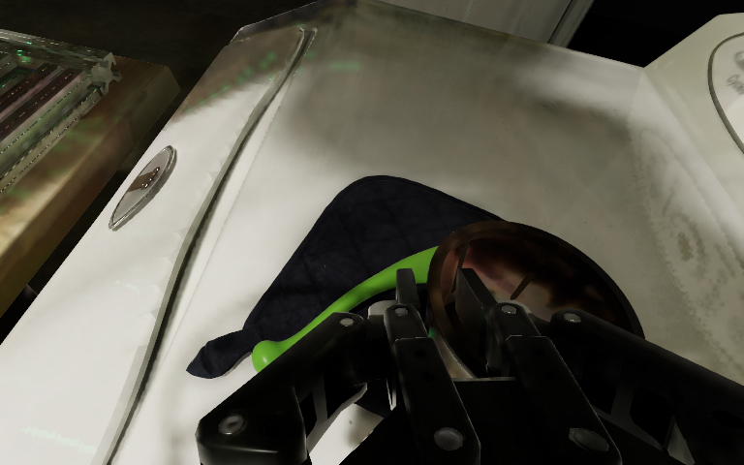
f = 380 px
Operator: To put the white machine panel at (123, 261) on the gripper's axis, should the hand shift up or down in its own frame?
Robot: down
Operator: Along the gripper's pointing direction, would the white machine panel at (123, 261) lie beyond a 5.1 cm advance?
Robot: yes
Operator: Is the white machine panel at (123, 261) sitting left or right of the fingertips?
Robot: left
